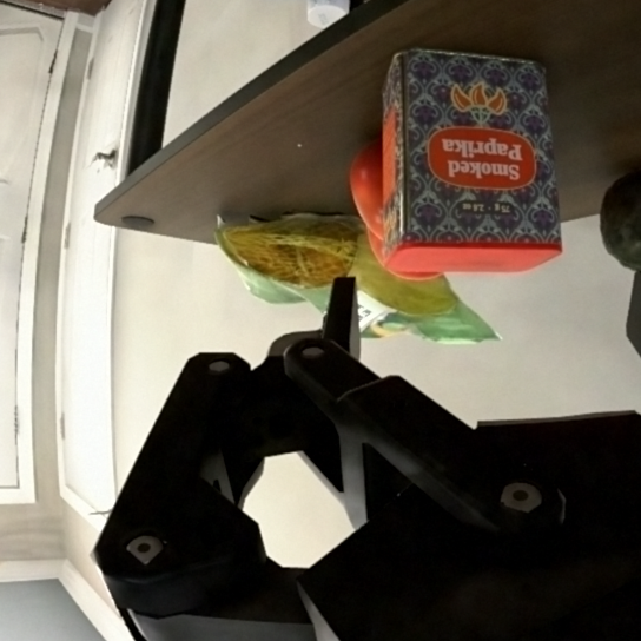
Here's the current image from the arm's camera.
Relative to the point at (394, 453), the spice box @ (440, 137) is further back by 4.4 inches.
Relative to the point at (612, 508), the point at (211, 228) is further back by 16.0 inches.
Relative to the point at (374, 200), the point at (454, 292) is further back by 6.6 inches.
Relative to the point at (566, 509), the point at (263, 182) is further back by 11.3 inches.
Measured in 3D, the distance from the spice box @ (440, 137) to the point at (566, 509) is 6.0 inches.
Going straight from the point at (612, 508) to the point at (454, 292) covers 14.8 inches.
